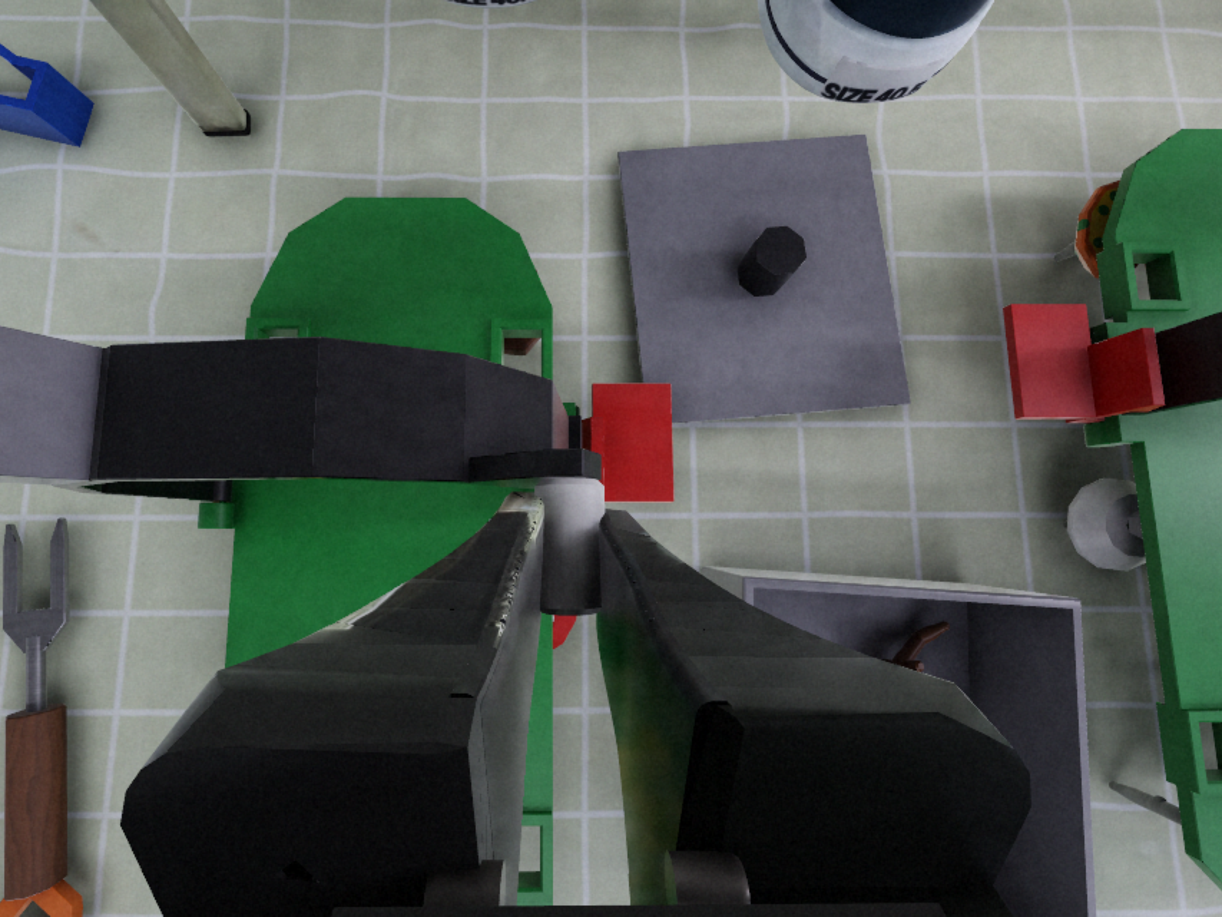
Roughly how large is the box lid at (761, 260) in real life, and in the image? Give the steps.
True span ≈ 12.4 cm
Endpoints: (749, 142), (778, 415)
Span in the image = √((778 - 749)² + (415 - 142)²) = 275 px
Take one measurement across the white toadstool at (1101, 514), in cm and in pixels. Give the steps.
True span ≈ 3.4 cm
Endpoints: (1097, 480), (1109, 568)
Span in the image = √((1109 - 1097)² + (568 - 480)²) = 89 px
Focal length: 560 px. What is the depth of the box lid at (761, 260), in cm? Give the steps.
Depth = focal length · true span / span in the image = 560 · 12.4 / 275 = 25.3 cm
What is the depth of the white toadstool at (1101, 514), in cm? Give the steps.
Depth = focal length · true span / span in the image = 560 · 3.4 / 89 = 21.4 cm
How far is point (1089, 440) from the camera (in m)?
0.206
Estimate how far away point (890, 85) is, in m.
0.172
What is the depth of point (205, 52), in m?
0.261
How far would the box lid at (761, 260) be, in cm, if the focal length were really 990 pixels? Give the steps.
Depth = focal length · true span / span in the image = 990 · 12.4 / 275 = 44.6 cm
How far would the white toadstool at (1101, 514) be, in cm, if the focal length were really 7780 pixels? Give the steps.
Depth = focal length · true span / span in the image = 7780 · 3.4 / 89 = 297.2 cm
